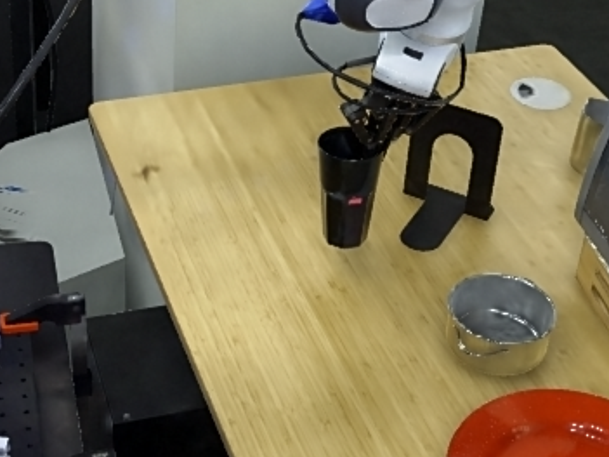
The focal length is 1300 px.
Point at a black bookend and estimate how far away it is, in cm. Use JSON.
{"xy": [472, 129], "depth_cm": 160.3}
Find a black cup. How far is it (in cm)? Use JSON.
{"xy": [344, 209], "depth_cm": 149.8}
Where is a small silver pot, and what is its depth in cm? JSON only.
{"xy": [486, 315], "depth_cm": 150.9}
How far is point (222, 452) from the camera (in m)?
1.799
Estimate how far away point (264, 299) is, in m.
1.513
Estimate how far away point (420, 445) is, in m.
1.337
